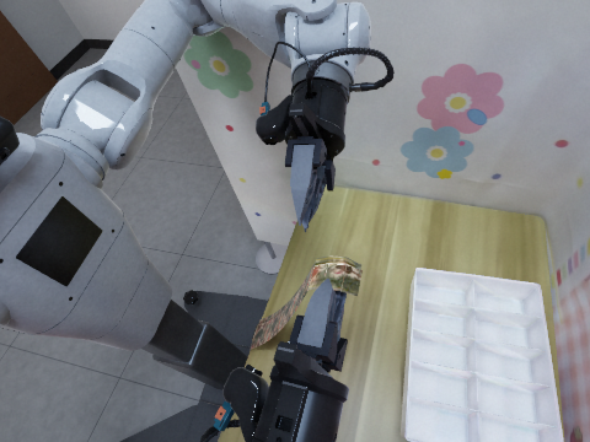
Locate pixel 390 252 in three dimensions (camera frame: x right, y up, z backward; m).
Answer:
(0.234, -0.077, -0.831)

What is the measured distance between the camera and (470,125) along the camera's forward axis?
0.687 m

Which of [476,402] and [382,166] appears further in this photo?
[382,166]

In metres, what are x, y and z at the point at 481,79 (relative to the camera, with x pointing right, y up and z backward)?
(0.337, 0.256, -0.603)

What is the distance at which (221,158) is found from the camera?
1.066 metres

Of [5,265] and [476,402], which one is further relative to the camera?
[476,402]

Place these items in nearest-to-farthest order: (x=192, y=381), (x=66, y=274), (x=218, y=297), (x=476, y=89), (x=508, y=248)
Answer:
(x=66, y=274), (x=476, y=89), (x=508, y=248), (x=192, y=381), (x=218, y=297)

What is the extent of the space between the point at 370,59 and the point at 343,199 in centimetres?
38.3

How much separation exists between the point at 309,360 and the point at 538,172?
0.713 m

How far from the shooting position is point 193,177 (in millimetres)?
2122

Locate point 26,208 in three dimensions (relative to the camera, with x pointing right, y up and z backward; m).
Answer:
(-0.302, 0.014, -0.413)

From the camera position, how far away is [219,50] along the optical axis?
0.744 metres

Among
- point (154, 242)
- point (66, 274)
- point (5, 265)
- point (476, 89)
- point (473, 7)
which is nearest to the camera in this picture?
point (5, 265)

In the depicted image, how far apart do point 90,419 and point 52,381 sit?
27.1 cm

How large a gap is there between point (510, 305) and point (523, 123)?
37.8 cm

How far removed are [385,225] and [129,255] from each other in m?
0.582

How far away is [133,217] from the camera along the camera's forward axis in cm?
201.3

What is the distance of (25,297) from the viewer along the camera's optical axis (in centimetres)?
42.7

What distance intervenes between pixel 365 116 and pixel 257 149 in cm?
33.8

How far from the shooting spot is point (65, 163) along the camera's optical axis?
45.6 centimetres

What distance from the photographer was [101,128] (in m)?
0.519

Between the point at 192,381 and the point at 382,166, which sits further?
the point at 192,381

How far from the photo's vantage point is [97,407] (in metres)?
1.468
